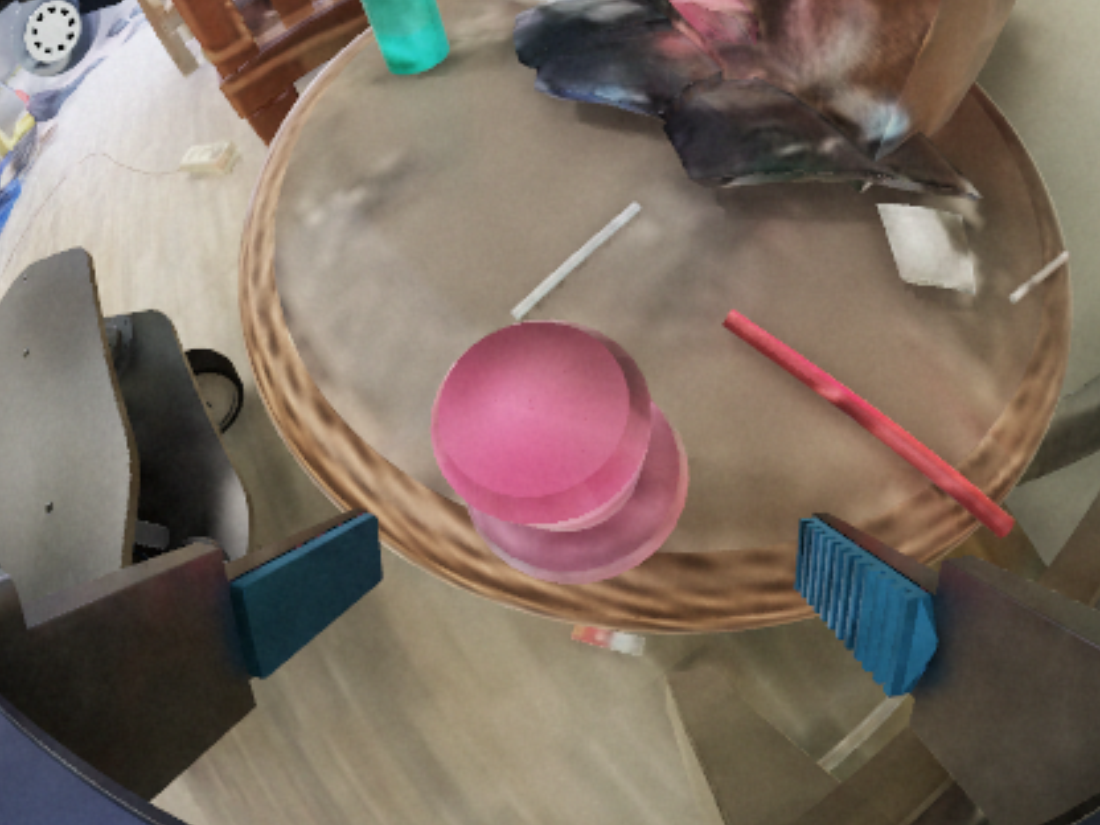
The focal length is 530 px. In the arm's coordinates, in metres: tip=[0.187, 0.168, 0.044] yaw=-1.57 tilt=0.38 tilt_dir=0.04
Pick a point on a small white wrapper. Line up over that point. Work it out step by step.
Small white wrapper: at (940, 236)
Where the gripper would land: (600, 568)
Offset right in the image ≈ 0.153 m
Offset up in the image ≈ 0.132 m
Image right, in the arm's axes = (cos(yaw), sin(yaw)) = (cos(-1.57), sin(-1.57)) = (0.001, -1.000)
Image up, in the arm's axes = (-sin(yaw), cos(yaw)) = (1.000, 0.001)
Move = offset right × image right + offset up × image up = 0.153 × (0.001, -1.000) + 0.132 × (1.000, 0.001) = (0.132, -0.153) m
Goal = tip + move = (0.187, 0.168) + (0.132, -0.153) = (0.319, 0.015) m
Length of the move = √(0.132² + (-0.153)²) = 0.202 m
Lined up before moving (within 0.02 m)? 0.202 ≥ 0.02, so no
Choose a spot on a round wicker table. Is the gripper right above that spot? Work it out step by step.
Round wicker table: at (445, 532)
Where the gripper would land: (600, 568)
Offset right in the image ≈ -0.056 m
Offset up in the image ≈ 0.010 m
Image right, in the arm's axes = (cos(yaw), sin(yaw)) = (cos(-1.57), sin(-1.57)) = (0.001, -1.000)
Image up, in the arm's axes = (-sin(yaw), cos(yaw)) = (1.000, 0.001)
Move = offset right × image right + offset up × image up = -0.056 × (0.001, -1.000) + 0.010 × (1.000, 0.001) = (0.010, 0.056) m
Goal = tip + move = (0.187, 0.168) + (0.010, 0.056) = (0.197, 0.224) m
Length of the move = √(0.010² + 0.056²) = 0.057 m
Lined up (within 0.02 m)? 0.057 ≥ 0.02, so no
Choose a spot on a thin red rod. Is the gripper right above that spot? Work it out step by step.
Thin red rod: at (942, 474)
Where the gripper would land: (600, 568)
Offset right in the image ≈ 0.133 m
Offset up in the image ≈ 0.027 m
Image right, in the arm's axes = (cos(yaw), sin(yaw)) = (cos(-1.57), sin(-1.57)) = (0.001, -1.000)
Image up, in the arm's axes = (-sin(yaw), cos(yaw)) = (1.000, 0.001)
Move = offset right × image right + offset up × image up = 0.133 × (0.001, -1.000) + 0.027 × (1.000, 0.001) = (0.027, -0.133) m
Goal = tip + move = (0.187, 0.168) + (0.027, -0.133) = (0.214, 0.035) m
Length of the move = √(0.027² + (-0.133)²) = 0.136 m
Lined up (within 0.02 m)? 0.136 ≥ 0.02, so no
